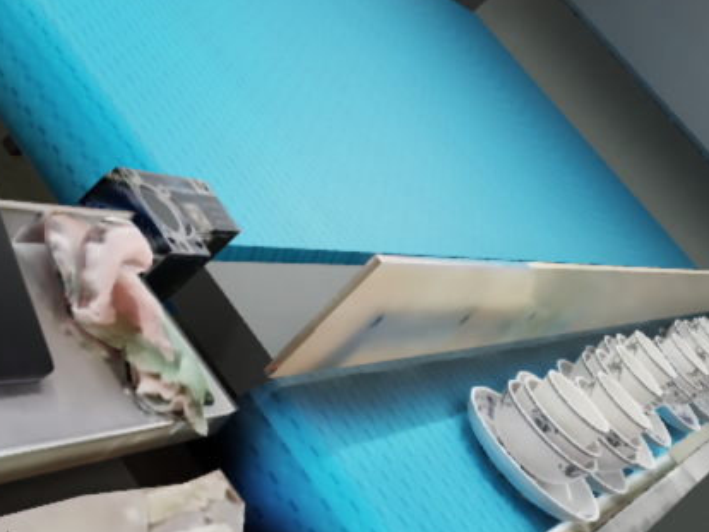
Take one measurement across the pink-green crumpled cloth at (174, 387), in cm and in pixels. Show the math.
Actual size ≈ 7.2 cm
Endpoints: (140, 338), (207, 434)
Apparent size = √((207 - 140)² + (434 - 338)²) = 117 px
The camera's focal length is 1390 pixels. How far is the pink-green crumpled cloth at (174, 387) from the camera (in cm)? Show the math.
Distance = focal length · actual size / apparent size = 1390 · 7.2 / 117 = 85.5 cm
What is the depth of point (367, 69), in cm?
230.1
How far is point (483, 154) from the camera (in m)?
2.574
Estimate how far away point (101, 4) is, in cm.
144.6
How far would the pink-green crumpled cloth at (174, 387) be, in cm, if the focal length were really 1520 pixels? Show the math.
Distance = focal length · actual size / apparent size = 1520 · 7.2 / 117 = 93.5 cm
